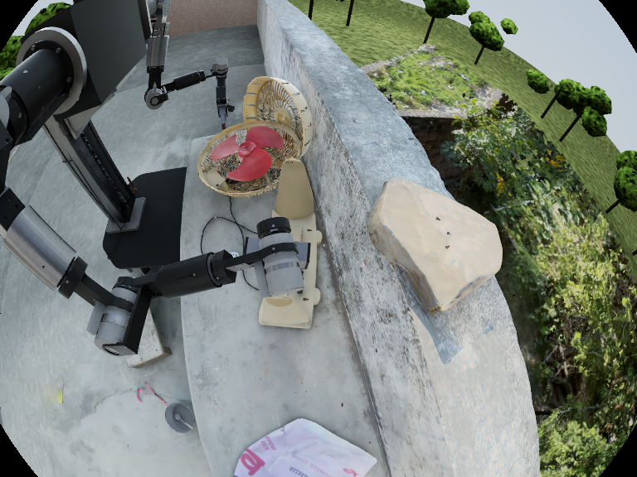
### What's the z-distance of the spot at <516, 371> from the camera in meters? Number only.
0.369

### So how far away from us is the spot at <75, 236> in this picture in meters? Number only.
1.137

### Along the viewing direction, how far away is the tan stone seen at <413, 227> in meters? Number only.
0.440

### How far does the camera sit from the spot at <345, 264> in meters? Number only.
0.737

### I want the one farther from the camera, the spot at <124, 153> or the spot at <395, 365>.
spot at <124, 153>

### How far off is the spot at <344, 262> from whoever took this picture in meters? Number only.
0.741

